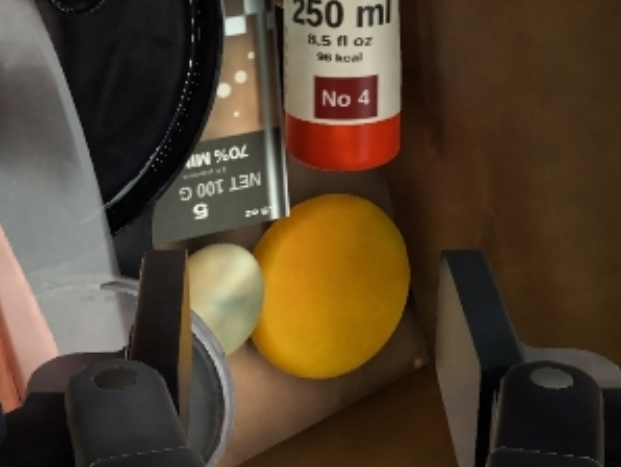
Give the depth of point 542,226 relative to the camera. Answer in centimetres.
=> 36.6 cm.
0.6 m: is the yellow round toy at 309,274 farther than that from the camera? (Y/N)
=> N.
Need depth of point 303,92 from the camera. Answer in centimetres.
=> 36.4 cm.
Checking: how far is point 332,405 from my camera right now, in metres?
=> 0.443 m.
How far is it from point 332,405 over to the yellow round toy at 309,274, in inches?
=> 2.0 in.
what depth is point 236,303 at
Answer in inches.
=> 15.8 in.
